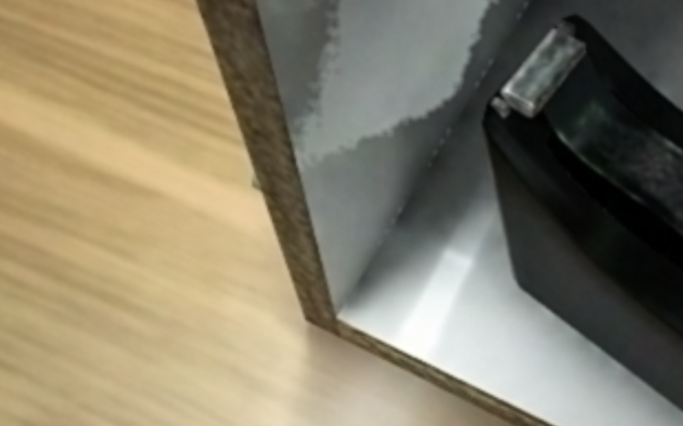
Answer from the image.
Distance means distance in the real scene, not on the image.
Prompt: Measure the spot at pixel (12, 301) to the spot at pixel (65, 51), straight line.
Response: 9.8 centimeters.

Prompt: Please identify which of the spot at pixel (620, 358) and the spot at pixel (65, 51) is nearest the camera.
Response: The spot at pixel (620, 358).

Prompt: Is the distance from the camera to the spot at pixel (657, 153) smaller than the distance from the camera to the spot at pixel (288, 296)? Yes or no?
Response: Yes.

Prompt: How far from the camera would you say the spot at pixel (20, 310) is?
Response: 25.4 centimeters.

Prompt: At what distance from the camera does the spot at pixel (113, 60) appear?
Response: 30.1 centimeters.

